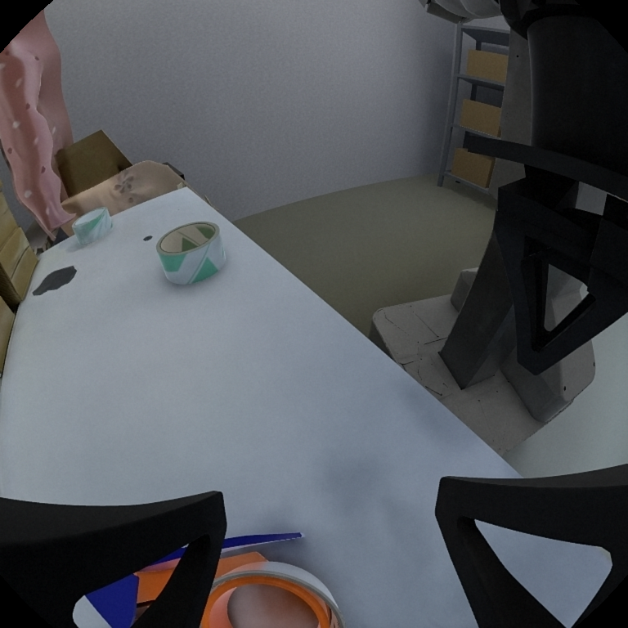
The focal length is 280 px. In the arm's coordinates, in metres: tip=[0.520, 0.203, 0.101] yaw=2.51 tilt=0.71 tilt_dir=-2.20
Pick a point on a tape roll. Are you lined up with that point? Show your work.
Tape roll: at (291, 576)
Where the gripper would land if lowered vertically: (322, 525)
Offset right in the picture ≈ -0.018 m
Offset up in the picture ≈ -0.032 m
Picture right, in the arm's axes = (cos(yaw), sin(yaw)) = (cos(2.51), sin(2.51)) = (-0.807, 0.590)
Picture up, in the arm's axes = (-sin(yaw), cos(yaw)) = (-0.590, -0.807)
Move = offset right * picture right + offset up * picture up = -0.018 * (-0.807, 0.590) + (-0.032) * (-0.590, -0.807) = (0.033, 0.015) m
New position = tip + move = (0.520, 0.203) + (0.033, 0.015) = (0.553, 0.218) m
Distance to move = sqrt(0.033^2 + 0.015^2) = 0.036 m
Lined up (within 0.02 m)? 0.036 >= 0.02, so no
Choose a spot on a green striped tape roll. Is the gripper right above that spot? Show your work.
Green striped tape roll: at (179, 248)
Where the gripper would land if lowered vertically: (322, 525)
Offset right in the picture ≈ -0.205 m
Offset up in the picture ≈ 0.329 m
Picture right, in the arm's axes = (cos(yaw), sin(yaw)) = (cos(2.51), sin(2.51)) = (-0.807, 0.590)
Picture up, in the arm's axes = (-sin(yaw), cos(yaw)) = (-0.590, -0.807)
Move = offset right * picture right + offset up * picture up = -0.205 * (-0.807, 0.590) + 0.329 * (-0.590, -0.807) = (-0.029, -0.386) m
New position = tip + move = (0.520, 0.203) + (-0.029, -0.386) = (0.491, -0.183) m
Distance to move = sqrt((-0.029)^2 + (-0.386)^2) = 0.387 m
Lined up (within 0.02 m)? 0.387 >= 0.02, so no
